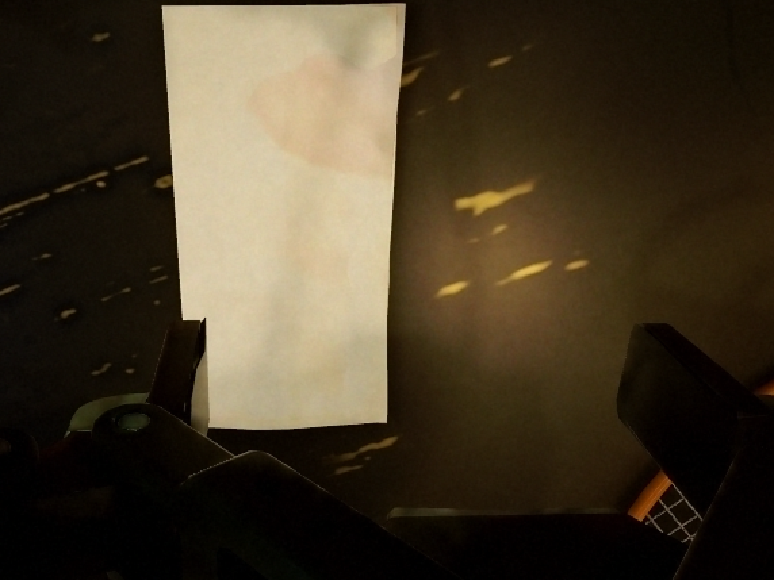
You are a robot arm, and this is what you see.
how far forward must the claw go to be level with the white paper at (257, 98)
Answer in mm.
137 mm.

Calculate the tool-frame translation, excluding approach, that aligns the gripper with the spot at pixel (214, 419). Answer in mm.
55 mm to the left / 98 mm down.

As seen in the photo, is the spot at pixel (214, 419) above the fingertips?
No.

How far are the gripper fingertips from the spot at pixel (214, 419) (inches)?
6.9 in.

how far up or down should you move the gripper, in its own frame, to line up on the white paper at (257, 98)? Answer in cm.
3.4 cm up.

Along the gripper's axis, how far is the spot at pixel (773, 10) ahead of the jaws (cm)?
13.9 cm.

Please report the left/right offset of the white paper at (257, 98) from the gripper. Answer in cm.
3.3 cm to the left.

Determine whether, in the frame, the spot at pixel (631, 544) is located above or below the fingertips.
Below.

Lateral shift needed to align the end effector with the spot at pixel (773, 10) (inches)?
5.9 in to the right.

